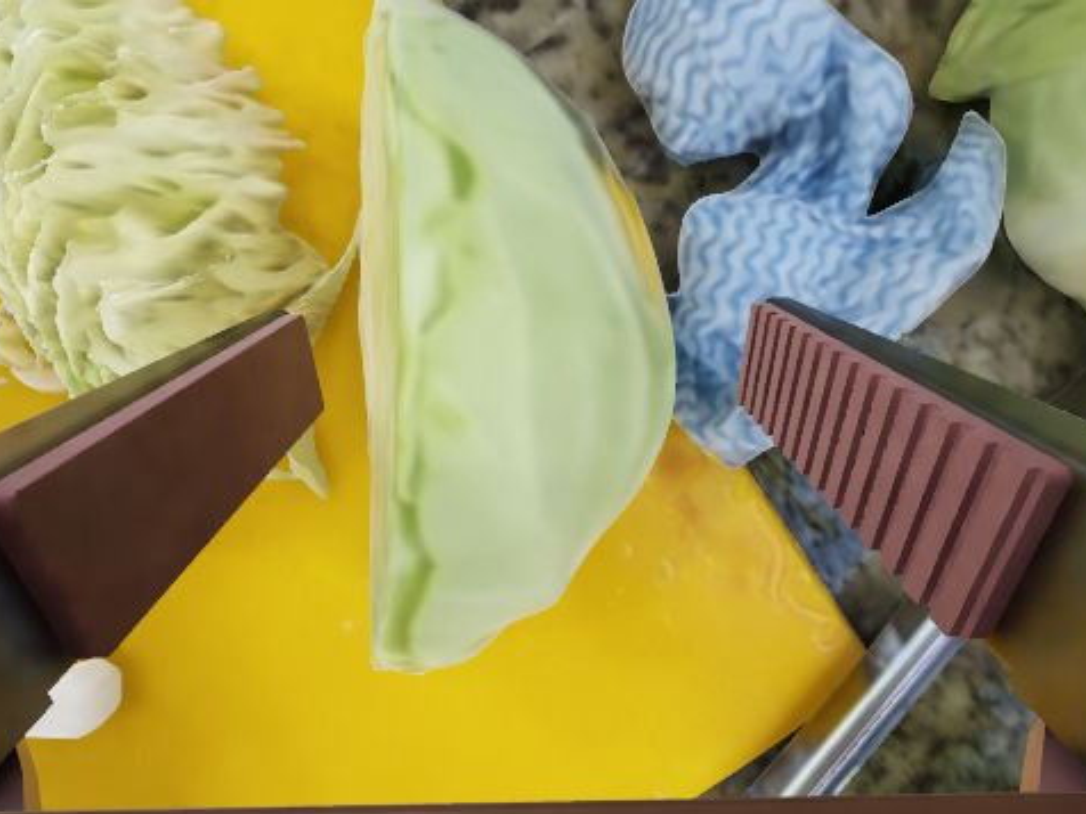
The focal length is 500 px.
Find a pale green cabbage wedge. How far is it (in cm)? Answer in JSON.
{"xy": [491, 281], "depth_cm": 7.6}
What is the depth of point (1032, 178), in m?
0.151
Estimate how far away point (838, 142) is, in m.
0.156
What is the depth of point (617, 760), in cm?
18.1
